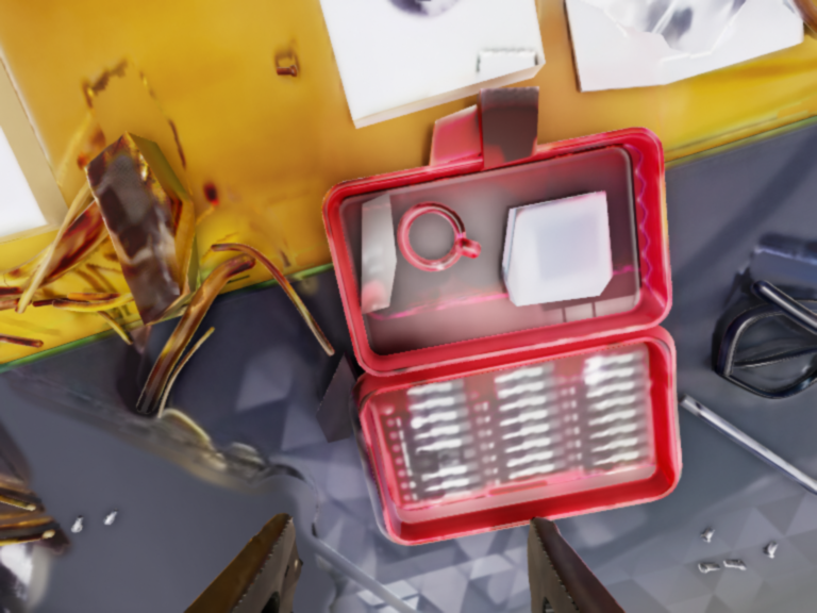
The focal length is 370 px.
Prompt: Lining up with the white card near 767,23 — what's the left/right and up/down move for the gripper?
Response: 6.6 inches right, 5.6 inches up.

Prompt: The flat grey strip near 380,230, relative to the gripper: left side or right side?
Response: Left.

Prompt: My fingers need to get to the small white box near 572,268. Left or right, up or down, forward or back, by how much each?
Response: 3.0 inches right, 1.3 inches up, 4.6 inches forward.

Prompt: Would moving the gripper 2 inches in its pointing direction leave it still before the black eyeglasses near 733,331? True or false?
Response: True.

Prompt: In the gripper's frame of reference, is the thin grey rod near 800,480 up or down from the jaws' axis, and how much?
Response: 3.8 inches down.

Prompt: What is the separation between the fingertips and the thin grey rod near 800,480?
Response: 10.9 inches.

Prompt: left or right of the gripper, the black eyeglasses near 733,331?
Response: Right.

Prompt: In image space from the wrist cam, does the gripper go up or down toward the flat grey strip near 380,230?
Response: Up.

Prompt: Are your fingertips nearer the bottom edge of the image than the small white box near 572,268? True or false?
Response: True.

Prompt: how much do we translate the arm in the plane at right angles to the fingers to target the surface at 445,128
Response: 0.5 inches right, 3.7 inches up.

